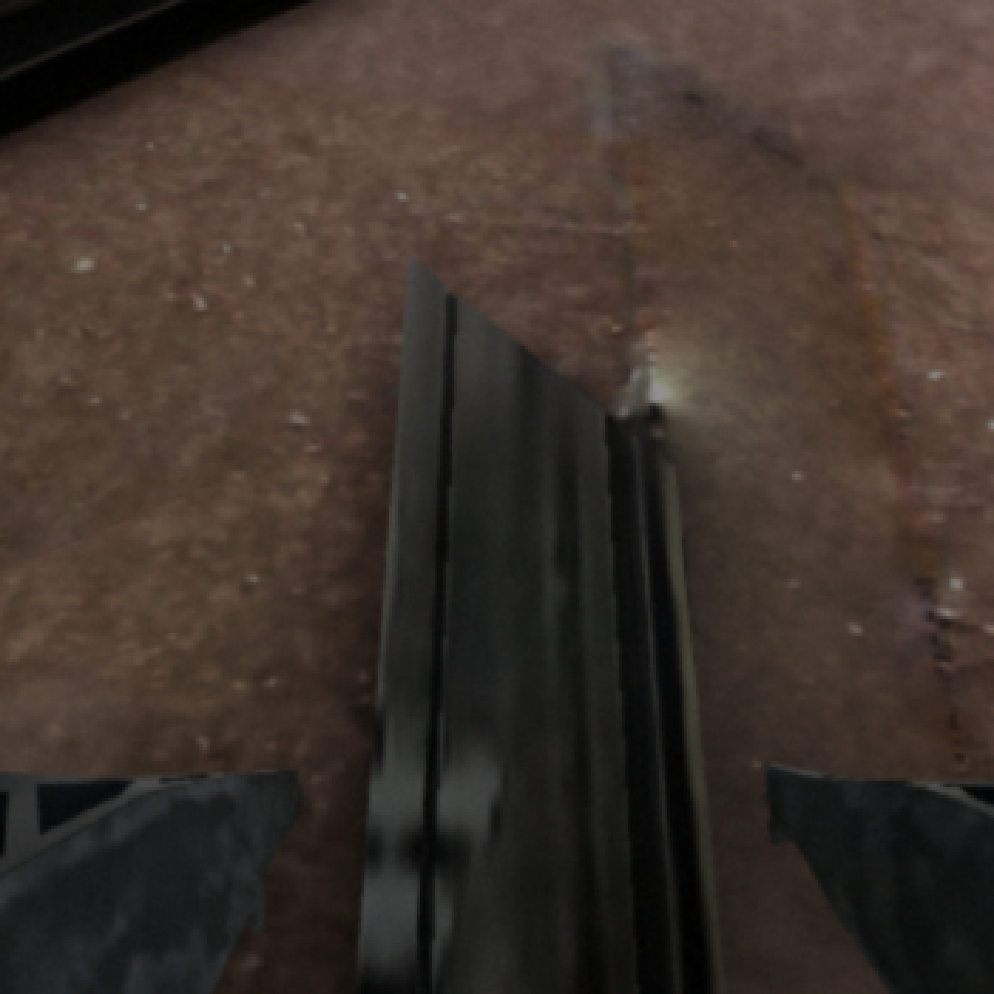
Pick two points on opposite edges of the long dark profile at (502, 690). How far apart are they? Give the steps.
Real size ≈ 4.4 cm
Edge pixels: (377, 690), (695, 690)
Size in pixels = 695 - 377 = 318 px
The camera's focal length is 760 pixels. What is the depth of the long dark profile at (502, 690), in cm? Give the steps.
Depth = focal length * real size / size in pixels = 760 * 4.4 / 318 = 10.5 cm
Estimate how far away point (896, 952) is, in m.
0.069
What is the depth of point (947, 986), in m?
0.061
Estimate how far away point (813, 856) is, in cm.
8.6
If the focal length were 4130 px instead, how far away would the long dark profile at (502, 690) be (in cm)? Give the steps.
Depth = focal length * real size / size in pixels = 4130 * 4.4 / 318 = 57.1 cm
